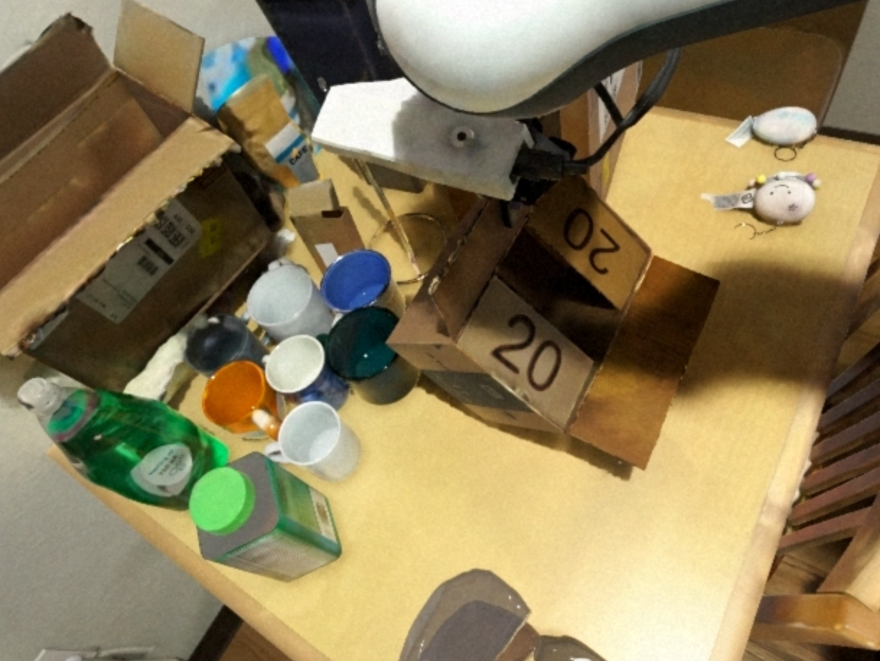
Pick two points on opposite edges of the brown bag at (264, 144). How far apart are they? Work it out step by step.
True size: about 9.1 cm
Edges: (245, 157), (295, 124)
Apparent size = sqrt((295 - 245)^2 + (157 - 124)^2) = 60 px
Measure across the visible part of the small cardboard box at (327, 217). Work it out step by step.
True size: about 8.1 cm
Edges: (298, 234), (347, 207)
Apparent size = sqrt((347 - 298)^2 + (234 - 207)^2) = 56 px
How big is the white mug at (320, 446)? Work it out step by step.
True size: about 10.5 cm
Edges: (284, 421), (354, 470)
Apparent size = sqrt((354 - 284)^2 + (470 - 421)^2) = 85 px
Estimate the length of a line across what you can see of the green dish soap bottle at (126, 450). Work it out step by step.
True size: about 10.9 cm
Edges: (110, 490), (148, 398)
Apparent size = sqrt((148 - 110)^2 + (490 - 398)^2) = 100 px
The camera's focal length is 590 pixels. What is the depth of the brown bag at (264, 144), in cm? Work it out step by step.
Depth = focal length * true size / apparent size = 590 * 9.1 / 60 = 89.5 cm
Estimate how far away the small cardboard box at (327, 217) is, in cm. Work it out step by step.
Depth = focal length * true size / apparent size = 590 * 8.1 / 56 = 85.3 cm
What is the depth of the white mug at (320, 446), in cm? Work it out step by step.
Depth = focal length * true size / apparent size = 590 * 10.5 / 85 = 72.9 cm
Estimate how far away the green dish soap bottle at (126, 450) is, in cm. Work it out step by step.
Depth = focal length * true size / apparent size = 590 * 10.9 / 100 = 64.3 cm
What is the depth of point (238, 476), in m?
0.55
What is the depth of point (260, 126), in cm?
87.0
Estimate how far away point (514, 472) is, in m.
0.69
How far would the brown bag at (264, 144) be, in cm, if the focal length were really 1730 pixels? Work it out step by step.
Depth = focal length * true size / apparent size = 1730 * 9.1 / 60 = 262.4 cm
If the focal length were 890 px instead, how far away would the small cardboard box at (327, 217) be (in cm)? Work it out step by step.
Depth = focal length * true size / apparent size = 890 * 8.1 / 56 = 128.7 cm
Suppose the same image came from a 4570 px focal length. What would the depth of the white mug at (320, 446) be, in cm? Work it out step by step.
Depth = focal length * true size / apparent size = 4570 * 10.5 / 85 = 564.5 cm
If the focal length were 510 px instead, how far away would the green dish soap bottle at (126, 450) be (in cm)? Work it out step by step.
Depth = focal length * true size / apparent size = 510 * 10.9 / 100 = 55.6 cm
